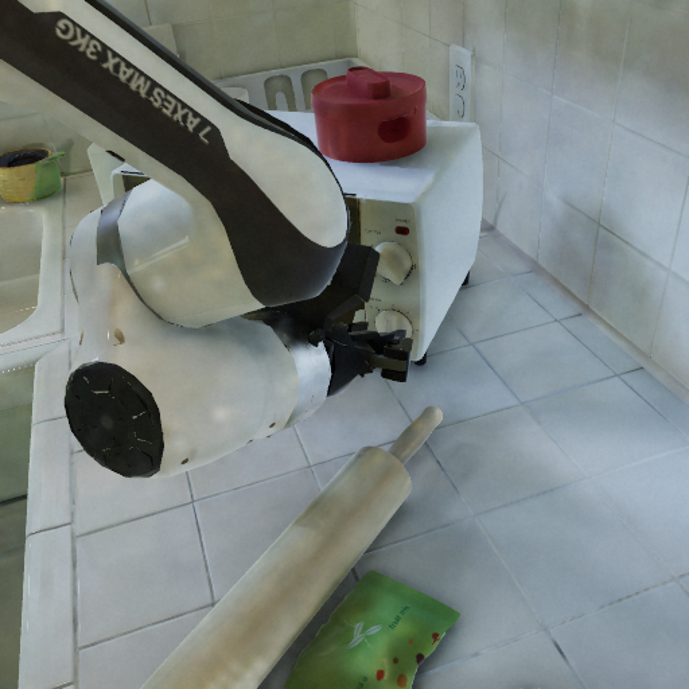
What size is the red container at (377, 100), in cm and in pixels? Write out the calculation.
True span ≈ 11.6 cm
Edge pixels: (313, 114), (426, 114)
Span in the image = 426 - 313 = 113 px
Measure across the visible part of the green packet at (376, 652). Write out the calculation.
True span ≈ 7.3 cm
Edge pixels: (328, 620), (413, 678)
Span in the image = √((413 - 328)² + (678 - 620)²) = 103 px
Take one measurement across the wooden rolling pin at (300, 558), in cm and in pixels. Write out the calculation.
True span ≈ 5.7 cm
Edge pixels: (278, 538), (334, 590)
Span in the image = √((334 - 278)² + (590 - 538)²) = 76 px
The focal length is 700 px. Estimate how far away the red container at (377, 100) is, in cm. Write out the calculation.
Depth = focal length × true span / span in the image = 700 × 11.6 / 113 = 71.9 cm
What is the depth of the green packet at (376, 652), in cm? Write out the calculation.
Depth = focal length × true span / span in the image = 700 × 7.3 / 103 = 49.6 cm
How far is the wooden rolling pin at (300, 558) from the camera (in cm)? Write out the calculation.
Depth = focal length × true span / span in the image = 700 × 5.7 / 76 = 52.5 cm
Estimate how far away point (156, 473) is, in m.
0.392
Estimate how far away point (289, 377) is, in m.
0.467
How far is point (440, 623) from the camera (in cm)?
49.3
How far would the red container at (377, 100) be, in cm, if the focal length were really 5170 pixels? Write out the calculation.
Depth = focal length × true span / span in the image = 5170 × 11.6 / 113 = 530.7 cm
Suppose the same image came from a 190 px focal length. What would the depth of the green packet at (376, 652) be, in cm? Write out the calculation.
Depth = focal length × true span / span in the image = 190 × 7.3 / 103 = 13.5 cm
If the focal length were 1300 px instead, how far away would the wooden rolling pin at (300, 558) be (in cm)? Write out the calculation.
Depth = focal length × true span / span in the image = 1300 × 5.7 / 76 = 97.5 cm
